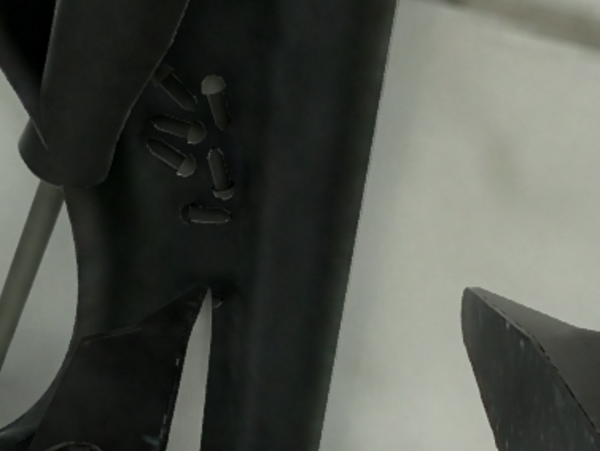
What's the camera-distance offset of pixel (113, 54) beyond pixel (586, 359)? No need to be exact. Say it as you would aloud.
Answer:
Four centimetres
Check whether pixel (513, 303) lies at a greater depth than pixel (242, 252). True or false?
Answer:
False
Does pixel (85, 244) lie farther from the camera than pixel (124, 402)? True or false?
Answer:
True
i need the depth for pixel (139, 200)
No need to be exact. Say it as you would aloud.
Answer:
Sixteen centimetres
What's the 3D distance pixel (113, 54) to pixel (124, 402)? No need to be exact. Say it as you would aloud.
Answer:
Six centimetres
